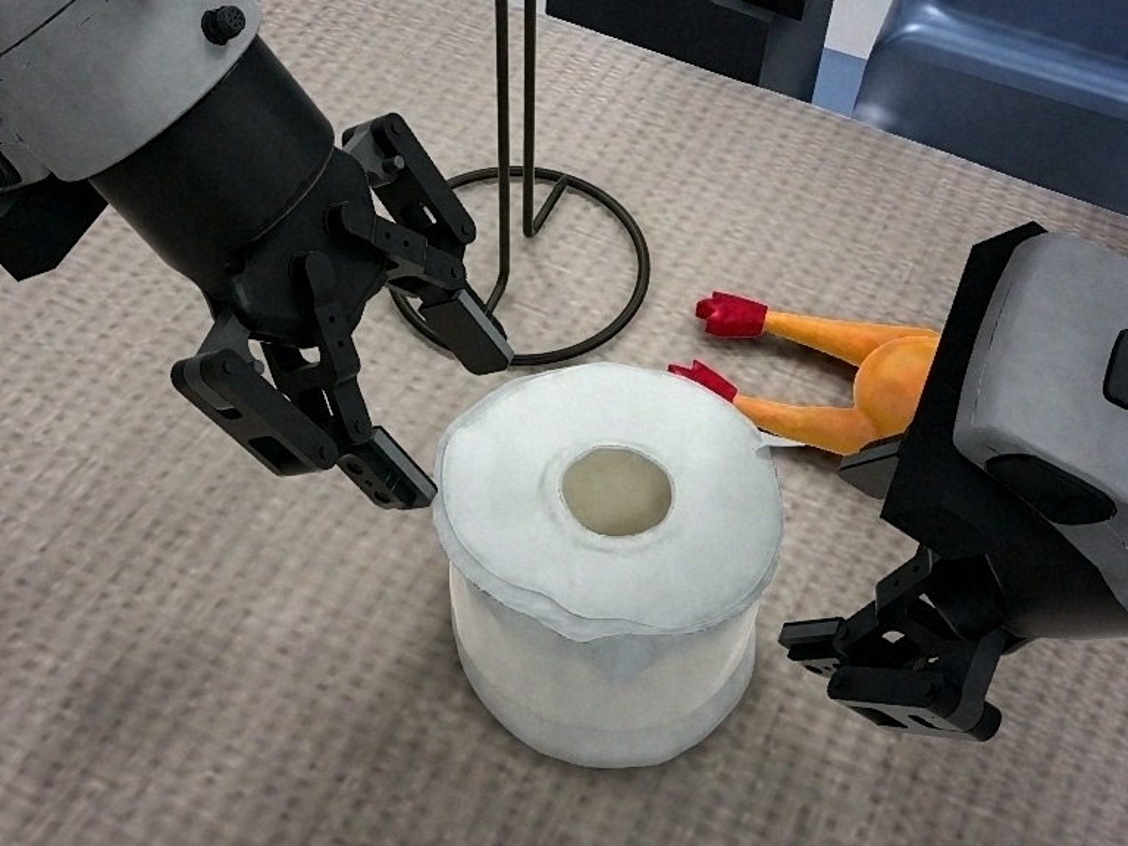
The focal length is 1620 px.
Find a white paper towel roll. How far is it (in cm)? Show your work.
Location: (564, 470)
Endpoints: (552, 756), (637, 367)
Apparent span = √((637 - 552)² + (756 - 367)²) = 398 px
Actual span ≈ 15.5 cm
Distance = focal length · actual span / apparent span = 1620 · 15.5 / 398 = 63.1 cm
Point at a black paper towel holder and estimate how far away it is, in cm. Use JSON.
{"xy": [458, 179], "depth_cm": 81.9}
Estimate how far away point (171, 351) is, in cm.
75.3
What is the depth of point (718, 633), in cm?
58.6
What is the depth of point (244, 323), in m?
0.547
